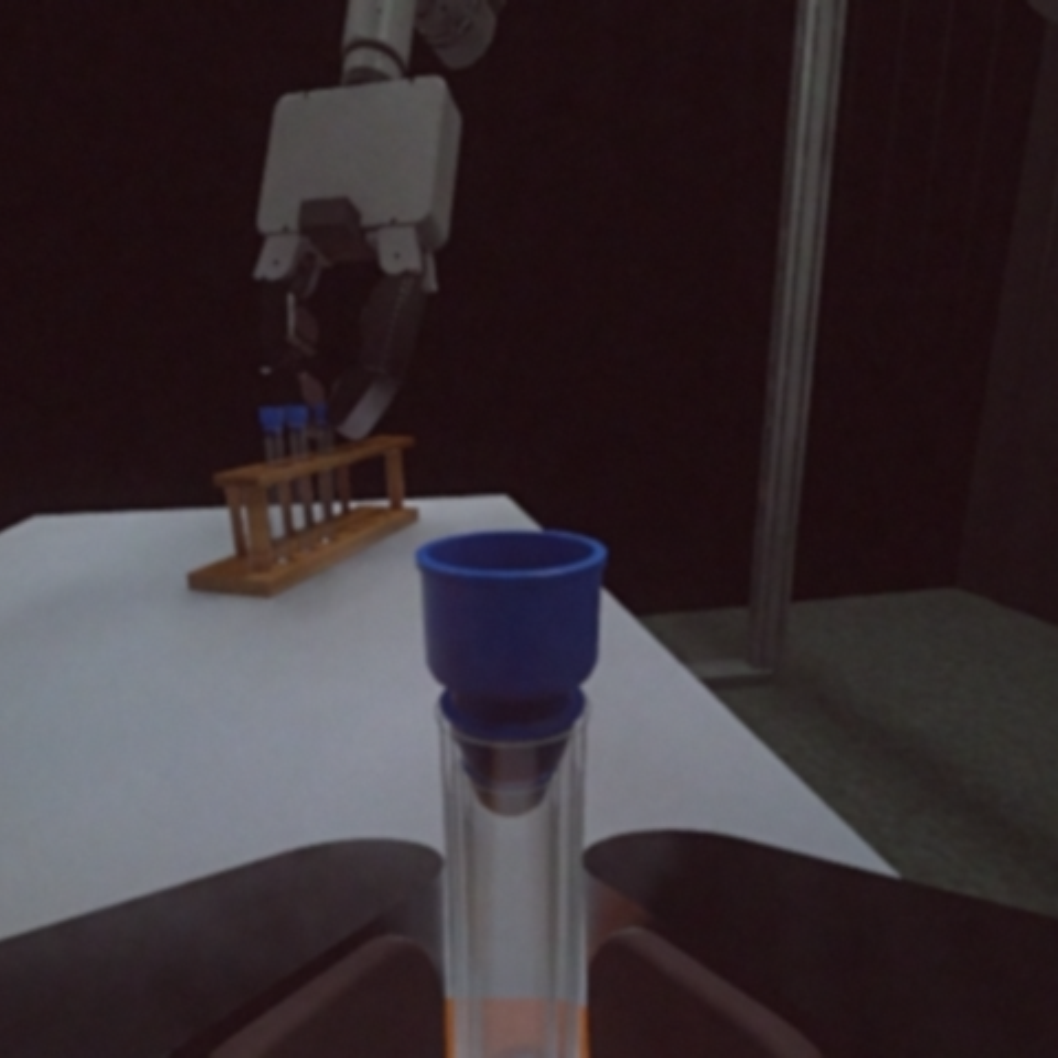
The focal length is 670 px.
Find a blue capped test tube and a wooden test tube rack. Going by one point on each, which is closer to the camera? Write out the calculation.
Blue capped test tube: pixel (538, 975), depth ≈ 5.8 cm
Wooden test tube rack: pixel (263, 578), depth ≈ 44.2 cm
Depths: 5.8 < 44.2
Closer: blue capped test tube
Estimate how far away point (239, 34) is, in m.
1.371
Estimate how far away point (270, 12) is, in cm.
139.6
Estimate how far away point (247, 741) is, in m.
0.274
